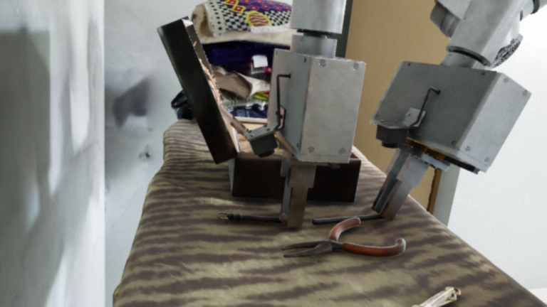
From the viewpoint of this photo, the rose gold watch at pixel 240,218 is 0.42 m away.
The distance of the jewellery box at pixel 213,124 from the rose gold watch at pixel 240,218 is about 0.11 m.
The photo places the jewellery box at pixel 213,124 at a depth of 0.45 m.
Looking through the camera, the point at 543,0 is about 0.70 m away.
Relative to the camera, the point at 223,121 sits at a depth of 0.45 m.
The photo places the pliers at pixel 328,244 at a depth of 0.38 m.
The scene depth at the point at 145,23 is 1.11 m.
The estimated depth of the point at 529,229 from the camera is 1.73 m.
